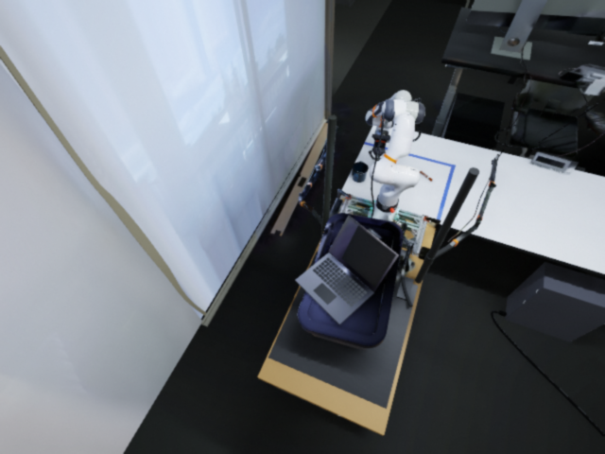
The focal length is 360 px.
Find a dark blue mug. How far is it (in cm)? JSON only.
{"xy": [358, 176], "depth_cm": 228.4}
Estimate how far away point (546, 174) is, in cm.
231.6
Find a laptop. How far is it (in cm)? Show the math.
Pixel: (342, 287)
Opposite edges: (319, 305), (375, 236)
Size in the image = √((375 - 319)² + (305 - 236)²) = 89 px
Actual size ≈ 40.8 cm
Distance from the camera = focal length × actual size / size in the image = 360 × 40.8 / 89 = 165.0 cm
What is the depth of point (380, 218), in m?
2.000
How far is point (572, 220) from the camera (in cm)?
210.5
